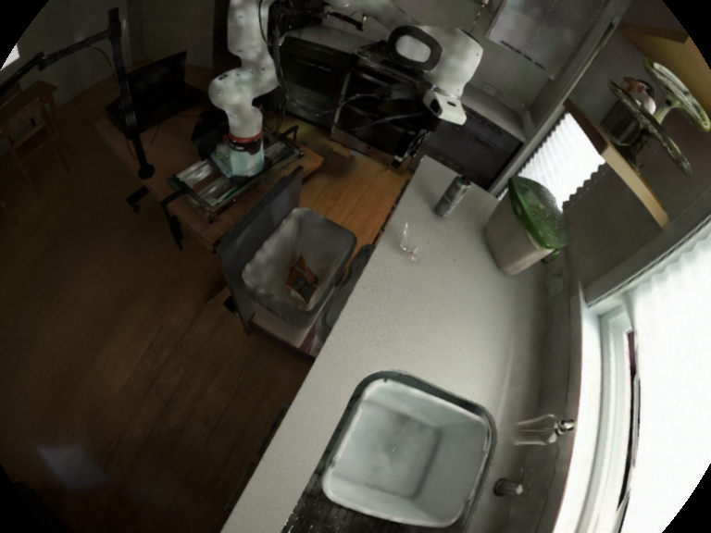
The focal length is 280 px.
What is the distance between the camera and the bin at (278, 253) (centimeters)?
Answer: 101.4 cm
What is the depth value of the grey cylindrical container at (458, 189) (centimeters)?
Answer: 75.6 cm
Let me know the depth of the white basin at (416, 452). In centimeters, please.
Answer: 68.0 cm
In this picture, how far from the camera is point (174, 72) (centimeters)?
Answer: 93.3 cm
Which is the more distant of point (317, 180) and point (268, 379)?
Answer: point (317, 180)
